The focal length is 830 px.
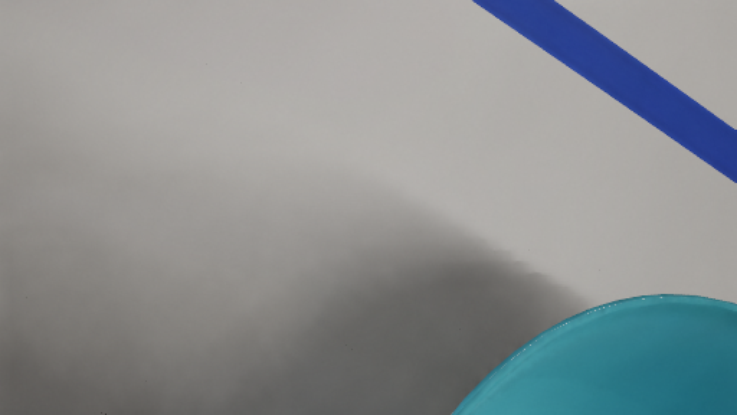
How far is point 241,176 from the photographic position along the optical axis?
22.3 centimetres

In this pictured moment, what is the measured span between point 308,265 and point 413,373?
1.63 inches

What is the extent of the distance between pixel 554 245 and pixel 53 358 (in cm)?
15.3

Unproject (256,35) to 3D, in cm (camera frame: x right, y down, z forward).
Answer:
(-3.2, -5.0, 24.0)

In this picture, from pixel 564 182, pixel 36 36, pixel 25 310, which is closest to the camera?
pixel 25 310

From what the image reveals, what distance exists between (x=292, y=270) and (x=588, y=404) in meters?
0.082

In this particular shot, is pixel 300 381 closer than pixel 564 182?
Yes

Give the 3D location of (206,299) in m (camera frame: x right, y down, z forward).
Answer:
(-0.040, 0.023, 0.208)

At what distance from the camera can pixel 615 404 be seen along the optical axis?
7.86 inches

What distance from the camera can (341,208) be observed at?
9.23 inches

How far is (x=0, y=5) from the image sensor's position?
20.9 centimetres

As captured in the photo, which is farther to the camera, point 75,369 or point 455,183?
point 455,183

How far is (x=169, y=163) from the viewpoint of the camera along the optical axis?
8.48 inches

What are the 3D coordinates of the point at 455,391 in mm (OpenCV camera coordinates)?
(24, 51, 232)

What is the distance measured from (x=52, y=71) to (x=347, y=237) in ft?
0.288

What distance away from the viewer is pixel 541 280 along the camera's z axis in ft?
0.849

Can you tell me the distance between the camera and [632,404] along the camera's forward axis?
200 mm

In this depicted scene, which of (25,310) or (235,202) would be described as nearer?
(25,310)

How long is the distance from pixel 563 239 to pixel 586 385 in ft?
0.284

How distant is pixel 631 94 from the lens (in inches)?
12.06

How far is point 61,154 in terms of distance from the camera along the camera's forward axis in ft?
0.667

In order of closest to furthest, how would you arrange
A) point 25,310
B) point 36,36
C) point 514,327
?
point 25,310 → point 36,36 → point 514,327

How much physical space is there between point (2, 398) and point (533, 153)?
17.4cm
